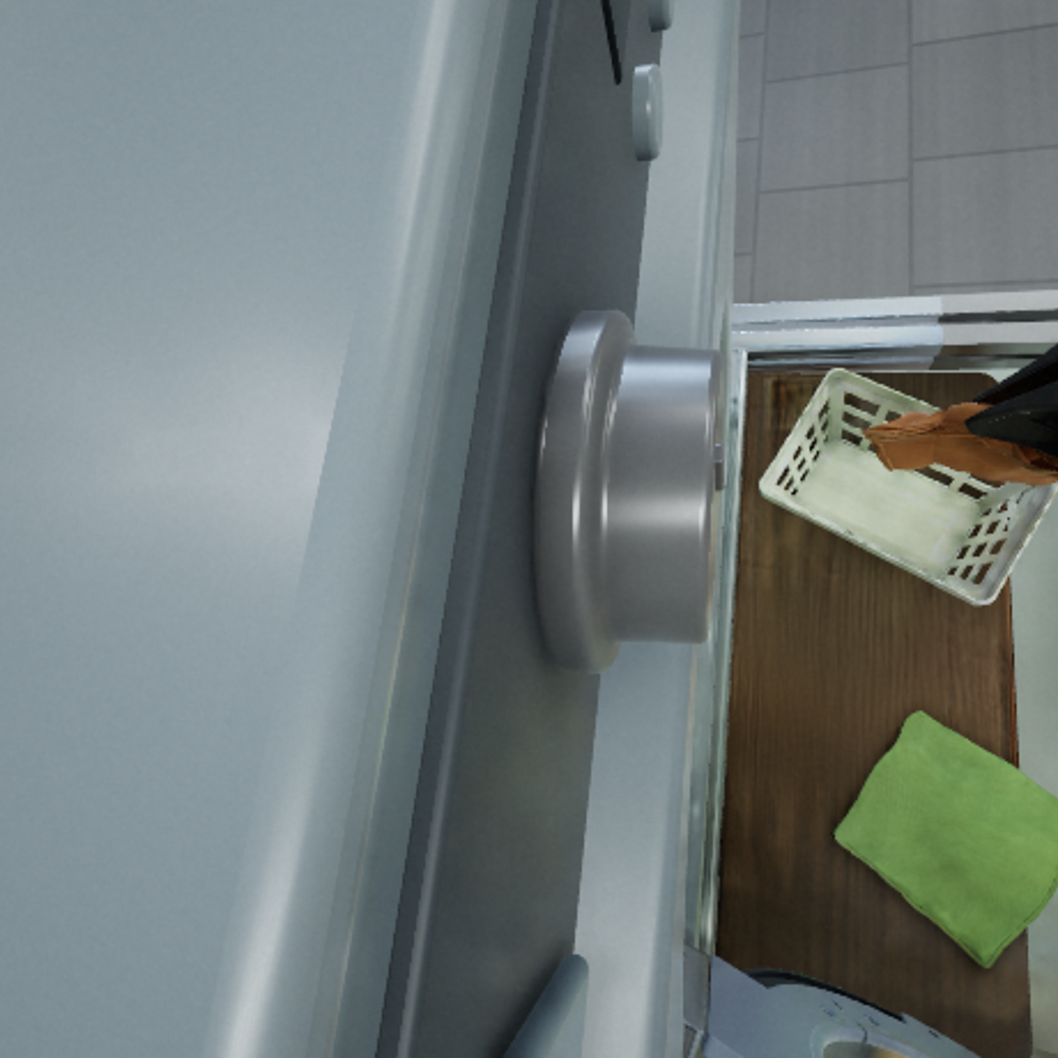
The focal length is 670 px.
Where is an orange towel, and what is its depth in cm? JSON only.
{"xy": [962, 451], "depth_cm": 35.9}
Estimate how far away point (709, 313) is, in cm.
14.7
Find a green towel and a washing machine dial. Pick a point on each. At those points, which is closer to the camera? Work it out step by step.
Green towel: at (962, 856), depth: about 40.1 cm
Washing machine dial: at (633, 520), depth: about 7.4 cm
Comparison: 7.4 < 40.1
Answer: washing machine dial
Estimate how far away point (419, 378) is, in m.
0.048
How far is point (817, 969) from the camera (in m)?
0.417
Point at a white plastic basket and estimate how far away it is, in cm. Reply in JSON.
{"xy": [877, 514], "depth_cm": 47.3}
